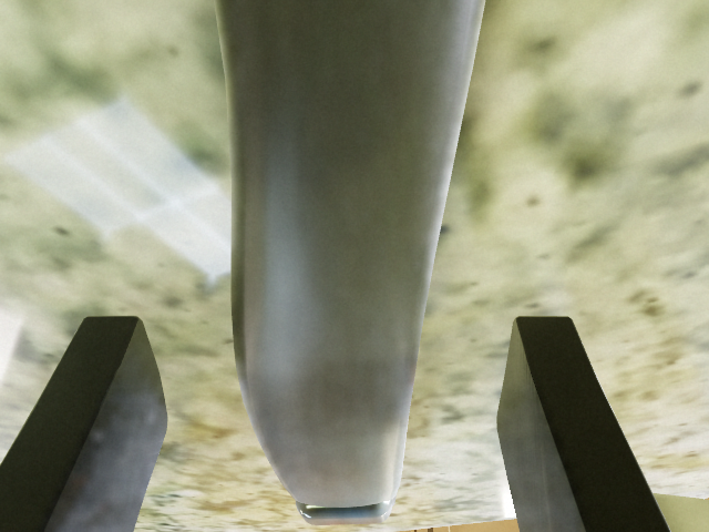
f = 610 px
Between point (x=377, y=510) and point (x=117, y=180), which is further from where the shot was taken?
Answer:
point (x=377, y=510)
Is point (x=173, y=459) nearer than 80 mm to the camera or not? True or false?
Answer:
false
Identify whichever of point (x=162, y=466) and point (x=669, y=336) lies farther from the camera.
Answer:
point (x=162, y=466)
Which object lies further away from the lens, point (x=173, y=0) or point (x=664, y=273)?
Answer:
point (x=664, y=273)
Point (x=173, y=459) to point (x=377, y=510), how far, in millimetres?
Answer:
58
In the actual world, point (x=664, y=273) is how far from point (x=669, y=336), in millimetres?
Answer:
21
